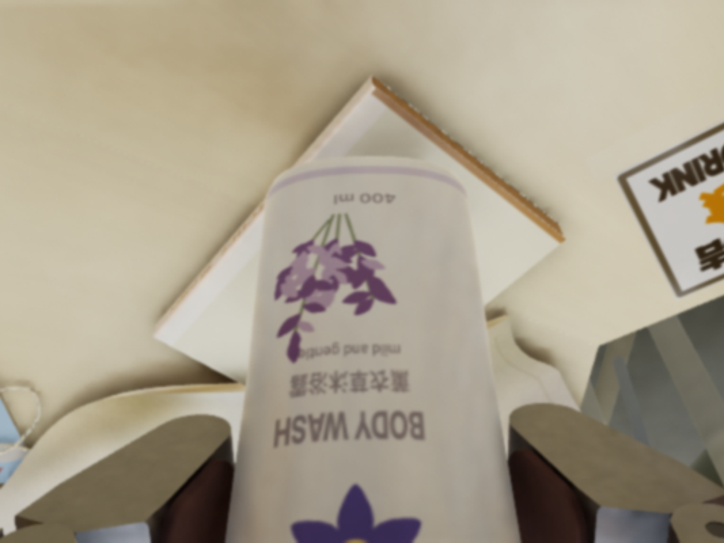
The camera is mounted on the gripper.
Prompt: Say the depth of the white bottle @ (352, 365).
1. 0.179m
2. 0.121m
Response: 1.

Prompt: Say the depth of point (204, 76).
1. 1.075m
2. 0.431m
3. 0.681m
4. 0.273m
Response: 4.

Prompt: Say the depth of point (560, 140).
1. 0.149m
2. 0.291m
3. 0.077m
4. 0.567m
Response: 2.

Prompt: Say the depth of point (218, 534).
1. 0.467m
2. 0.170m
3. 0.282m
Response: 2.

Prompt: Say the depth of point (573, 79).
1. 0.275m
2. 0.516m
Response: 1.

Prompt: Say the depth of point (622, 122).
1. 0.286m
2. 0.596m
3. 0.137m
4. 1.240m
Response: 1.

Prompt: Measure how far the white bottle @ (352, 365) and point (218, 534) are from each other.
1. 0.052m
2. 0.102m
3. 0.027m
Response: 1.

